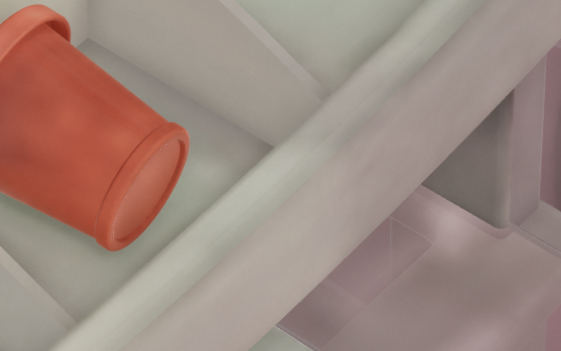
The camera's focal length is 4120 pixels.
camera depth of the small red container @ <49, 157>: 597mm
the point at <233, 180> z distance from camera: 619mm
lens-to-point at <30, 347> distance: 588mm
